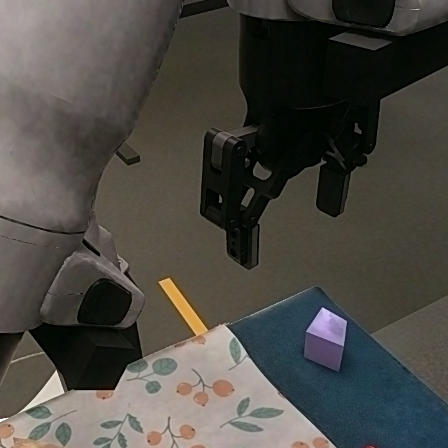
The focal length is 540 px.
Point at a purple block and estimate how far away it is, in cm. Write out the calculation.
Pixel: (322, 350)
Edges: (320, 364), (330, 311)
Apparent span = sqrt((330 - 320)^2 + (364 - 311)^2) = 54 px
Real span ≈ 7.2 cm
Distance from the camera = focal length * real span / apparent span = 540 * 7.2 / 54 = 72.0 cm
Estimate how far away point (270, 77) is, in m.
0.296
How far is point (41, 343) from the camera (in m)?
0.272
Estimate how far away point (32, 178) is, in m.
0.186
